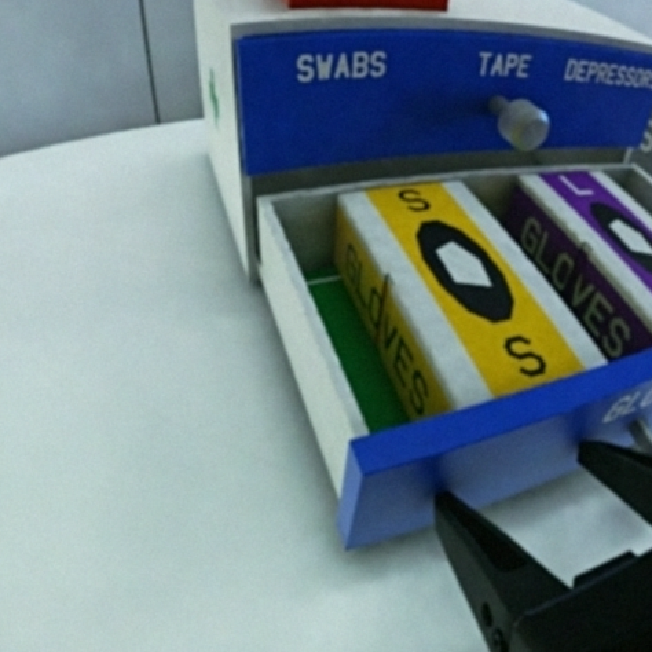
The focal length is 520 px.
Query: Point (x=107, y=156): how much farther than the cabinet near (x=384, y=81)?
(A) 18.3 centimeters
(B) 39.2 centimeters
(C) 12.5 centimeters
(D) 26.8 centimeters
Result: A
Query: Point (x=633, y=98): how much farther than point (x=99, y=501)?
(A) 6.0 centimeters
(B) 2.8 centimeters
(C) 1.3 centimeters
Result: A
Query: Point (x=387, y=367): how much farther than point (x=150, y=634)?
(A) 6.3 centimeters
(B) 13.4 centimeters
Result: A
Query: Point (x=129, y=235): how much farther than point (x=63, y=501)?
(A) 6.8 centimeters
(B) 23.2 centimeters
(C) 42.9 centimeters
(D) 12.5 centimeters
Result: D
